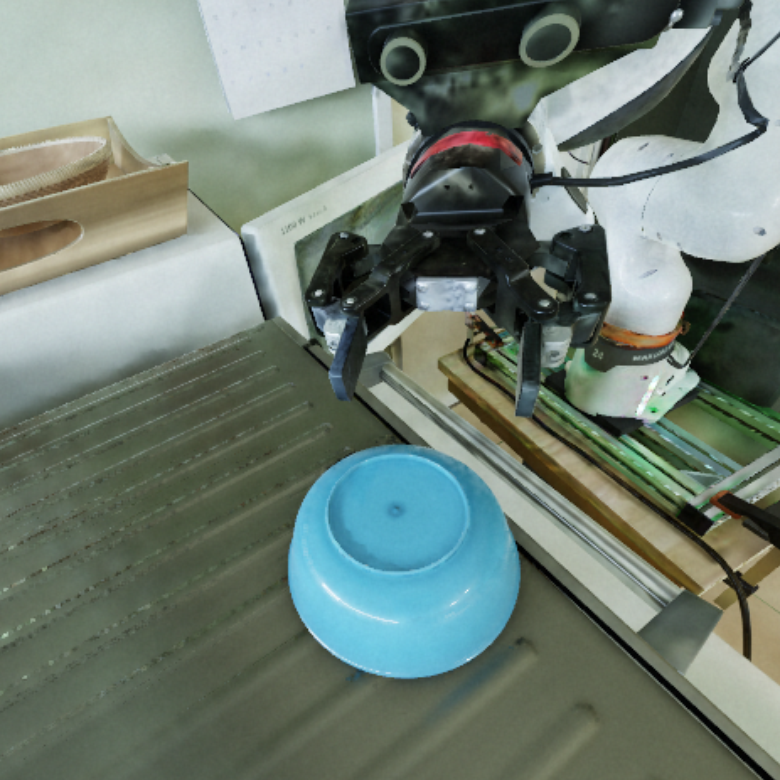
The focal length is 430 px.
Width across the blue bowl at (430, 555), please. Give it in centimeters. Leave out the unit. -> 10.5
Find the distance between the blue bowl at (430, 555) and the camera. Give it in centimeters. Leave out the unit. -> 17.8
